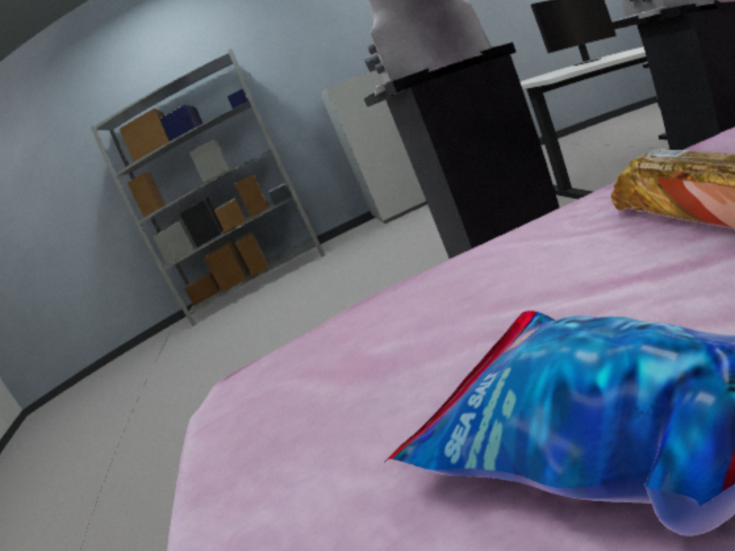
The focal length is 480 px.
Of the spot at pixel (520, 108) and the spot at pixel (717, 450), the one sitting further away is the spot at pixel (520, 108).
The camera is separated from the blue snack bag at (575, 424) by 14.2cm.
Relative to the camera, the spot at pixel (709, 268) sits at a depth of 25.1cm.
Measured from the camera, the spot at pixel (693, 491) is 9.0cm away.
From where the picture was taken, the spot at pixel (726, 421) is about 9.2cm away.
Seen from the camera, the spot at pixel (414, 517) lies at a depth of 19.1cm.
In this image, the depth of the spot at pixel (730, 209) is roughly 26.2cm.
